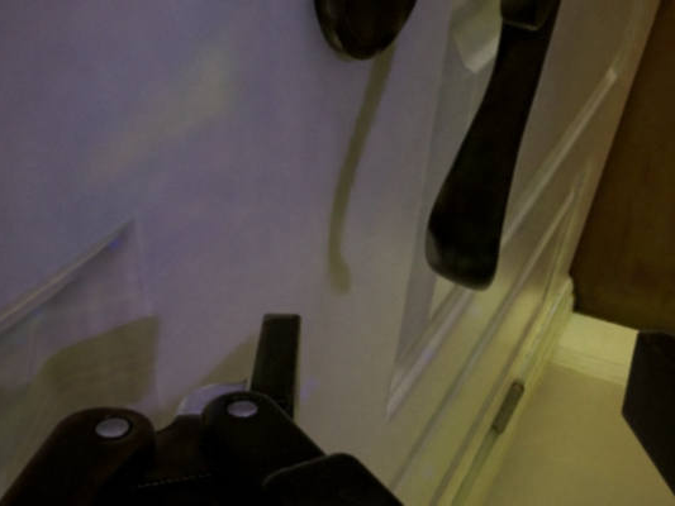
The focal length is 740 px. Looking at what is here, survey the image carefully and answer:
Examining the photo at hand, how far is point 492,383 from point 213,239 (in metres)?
0.708

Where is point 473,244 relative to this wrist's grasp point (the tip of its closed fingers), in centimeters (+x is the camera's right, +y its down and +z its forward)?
(1.3, -2.4, 5.4)

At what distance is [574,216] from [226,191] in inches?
34.88

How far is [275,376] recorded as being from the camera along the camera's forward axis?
0.128m

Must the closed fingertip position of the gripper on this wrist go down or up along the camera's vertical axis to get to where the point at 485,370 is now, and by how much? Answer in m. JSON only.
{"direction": "down", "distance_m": 0.098}

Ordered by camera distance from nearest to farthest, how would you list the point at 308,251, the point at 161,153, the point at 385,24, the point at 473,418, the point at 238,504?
1. the point at 238,504
2. the point at 161,153
3. the point at 385,24
4. the point at 308,251
5. the point at 473,418

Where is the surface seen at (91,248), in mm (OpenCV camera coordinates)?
(-50, -1, 150)

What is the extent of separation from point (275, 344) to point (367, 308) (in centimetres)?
18.4

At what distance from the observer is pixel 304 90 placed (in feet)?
0.665

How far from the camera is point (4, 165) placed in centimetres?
12.3

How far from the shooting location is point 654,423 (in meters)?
0.145

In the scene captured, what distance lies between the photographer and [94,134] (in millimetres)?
139

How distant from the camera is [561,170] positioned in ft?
2.320

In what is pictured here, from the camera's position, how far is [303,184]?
0.223 m

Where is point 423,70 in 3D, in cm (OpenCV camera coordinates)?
(3.2, -6.9, 27.7)

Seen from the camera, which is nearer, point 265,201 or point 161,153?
point 161,153

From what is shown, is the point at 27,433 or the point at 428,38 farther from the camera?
the point at 428,38

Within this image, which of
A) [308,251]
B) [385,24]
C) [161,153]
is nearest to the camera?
[161,153]

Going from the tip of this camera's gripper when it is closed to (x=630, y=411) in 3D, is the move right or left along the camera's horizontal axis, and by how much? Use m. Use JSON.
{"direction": "right", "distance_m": 0.035}

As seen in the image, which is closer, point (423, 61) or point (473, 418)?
point (423, 61)

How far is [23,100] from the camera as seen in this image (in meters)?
0.122

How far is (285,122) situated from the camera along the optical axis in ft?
0.655

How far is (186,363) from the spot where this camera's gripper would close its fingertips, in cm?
7.6

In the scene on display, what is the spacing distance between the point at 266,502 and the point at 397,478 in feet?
1.628

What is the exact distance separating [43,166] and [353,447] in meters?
0.289

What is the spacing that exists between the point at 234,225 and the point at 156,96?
5.2 centimetres

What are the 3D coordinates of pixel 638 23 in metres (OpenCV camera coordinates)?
(0.344, -0.262, 0.843)
